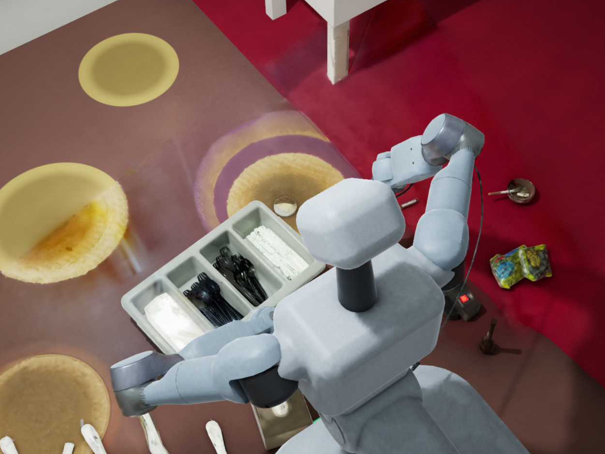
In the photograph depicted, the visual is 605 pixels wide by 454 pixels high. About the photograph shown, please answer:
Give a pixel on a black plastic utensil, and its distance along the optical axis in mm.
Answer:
(239, 269), 2672 mm

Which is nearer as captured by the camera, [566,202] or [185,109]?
[566,202]

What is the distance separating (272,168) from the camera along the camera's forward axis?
9.639ft

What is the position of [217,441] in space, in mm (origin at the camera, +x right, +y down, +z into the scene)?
(-218, 551, 2413)

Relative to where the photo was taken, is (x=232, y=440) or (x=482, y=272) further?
(x=482, y=272)

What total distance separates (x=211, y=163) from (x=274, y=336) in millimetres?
1302

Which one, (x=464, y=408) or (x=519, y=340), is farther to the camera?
(x=519, y=340)

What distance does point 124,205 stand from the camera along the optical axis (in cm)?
286.8

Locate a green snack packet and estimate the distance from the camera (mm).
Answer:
(529, 256), 2656 mm

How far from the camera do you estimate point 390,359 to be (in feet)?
5.829

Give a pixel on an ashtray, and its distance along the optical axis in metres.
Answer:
(524, 190), 2.847 metres

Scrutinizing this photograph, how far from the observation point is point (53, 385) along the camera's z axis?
8.319ft

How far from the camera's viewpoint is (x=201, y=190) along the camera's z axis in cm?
289.6

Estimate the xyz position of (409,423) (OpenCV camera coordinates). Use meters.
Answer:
(0.222, 0.407, 1.947)

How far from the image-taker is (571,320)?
2.610m

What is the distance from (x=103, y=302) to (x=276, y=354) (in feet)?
3.630

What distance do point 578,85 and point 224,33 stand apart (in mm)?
1213

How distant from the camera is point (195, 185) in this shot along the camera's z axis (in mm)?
2907

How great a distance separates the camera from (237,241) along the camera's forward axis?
8.777 feet

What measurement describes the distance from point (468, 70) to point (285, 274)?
1012 mm
